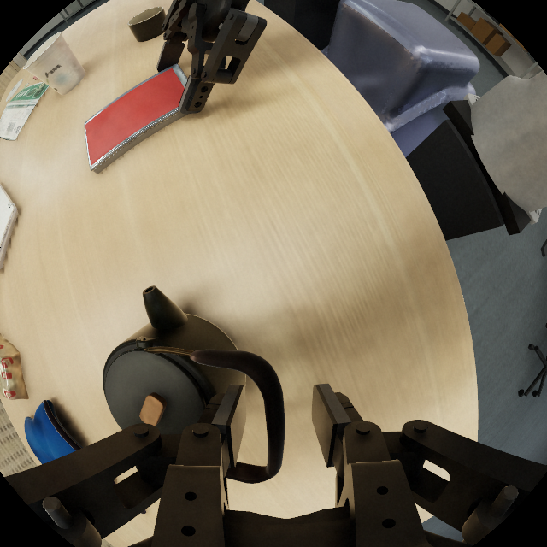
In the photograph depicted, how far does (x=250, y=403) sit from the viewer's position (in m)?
0.16

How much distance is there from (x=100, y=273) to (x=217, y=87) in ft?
0.68

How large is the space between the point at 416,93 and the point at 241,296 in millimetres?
393

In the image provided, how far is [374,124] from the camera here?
172mm

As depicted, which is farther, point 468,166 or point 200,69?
point 468,166

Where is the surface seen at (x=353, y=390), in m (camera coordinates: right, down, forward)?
(0.064, 0.094, 0.163)

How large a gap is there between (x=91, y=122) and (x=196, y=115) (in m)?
0.13

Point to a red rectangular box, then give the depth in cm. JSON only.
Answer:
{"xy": [122, 120], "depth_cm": 15.8}

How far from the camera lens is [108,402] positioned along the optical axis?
0.10m

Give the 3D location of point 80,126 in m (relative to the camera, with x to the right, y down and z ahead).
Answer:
(-0.233, -0.178, 0.172)

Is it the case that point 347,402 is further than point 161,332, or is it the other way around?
point 161,332

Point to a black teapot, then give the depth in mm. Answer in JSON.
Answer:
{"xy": [185, 340], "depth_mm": 120}

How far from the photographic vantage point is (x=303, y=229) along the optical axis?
168mm

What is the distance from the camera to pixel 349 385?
163mm

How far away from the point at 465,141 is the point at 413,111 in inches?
6.42

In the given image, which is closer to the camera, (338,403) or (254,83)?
(338,403)

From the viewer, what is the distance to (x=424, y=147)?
0.774 feet

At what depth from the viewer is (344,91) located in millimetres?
174

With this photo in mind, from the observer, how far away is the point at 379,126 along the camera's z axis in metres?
0.17
